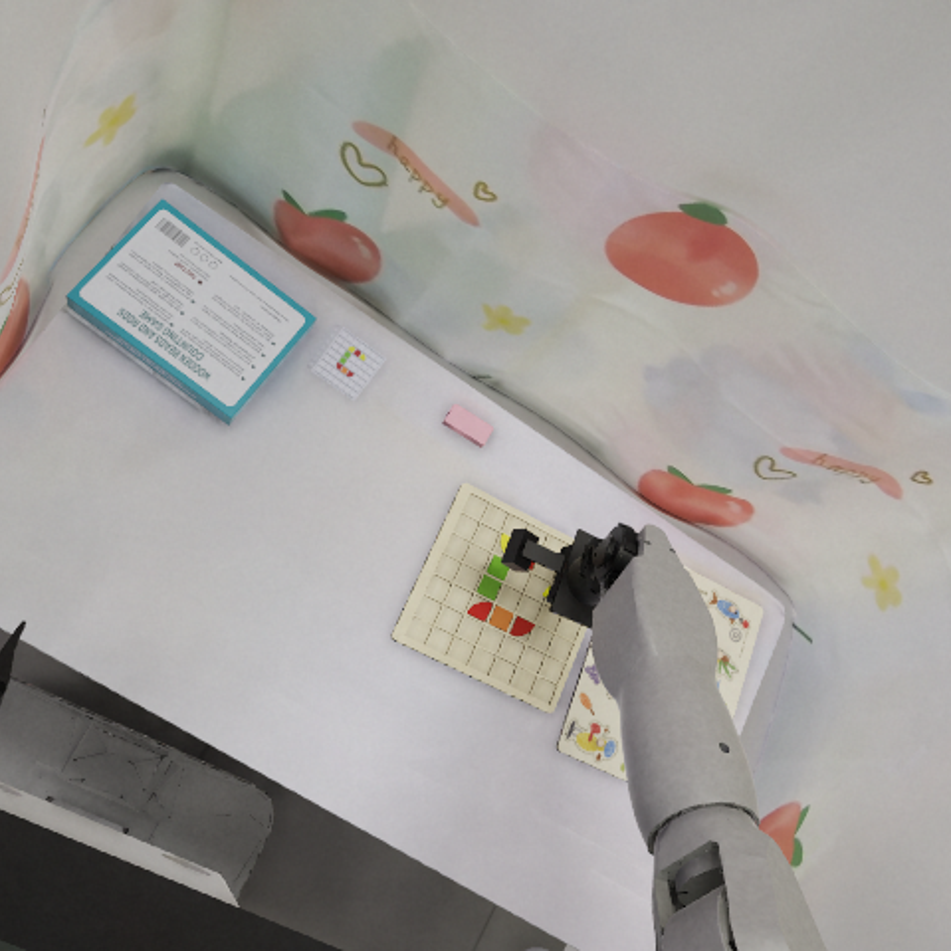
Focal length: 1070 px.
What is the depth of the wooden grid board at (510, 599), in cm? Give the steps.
Physical size ≈ 22.1 cm
Opposite edges: (426, 560), (584, 634)
Size in pixels = √((584 - 426)² + (634 - 560)²) = 174 px
Distance = focal length · physical size / size in pixels = 1070 · 22.1 / 174 = 135.9 cm
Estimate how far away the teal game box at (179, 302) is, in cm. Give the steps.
Physical size ≈ 22.2 cm
Opposite edges: (111, 249), (272, 374)
Size in pixels = √((272 - 111)² + (374 - 249)²) = 204 px
Distance = focal length · physical size / size in pixels = 1070 · 22.2 / 204 = 116.4 cm
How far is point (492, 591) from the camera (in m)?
1.321
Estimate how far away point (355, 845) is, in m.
1.913
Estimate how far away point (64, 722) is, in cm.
157.0
